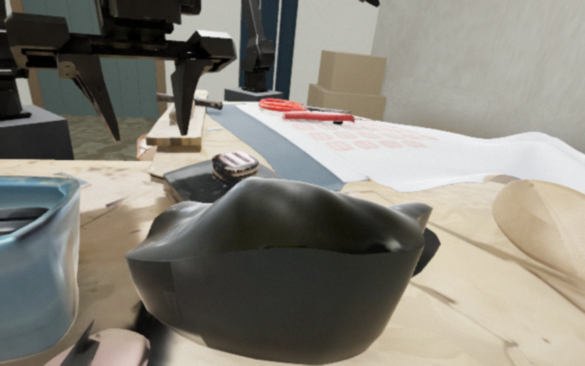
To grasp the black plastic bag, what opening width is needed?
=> 0.103 metres
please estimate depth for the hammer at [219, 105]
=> 0.678 metres
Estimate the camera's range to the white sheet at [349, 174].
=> 0.431 metres
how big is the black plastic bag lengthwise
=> 0.147 metres
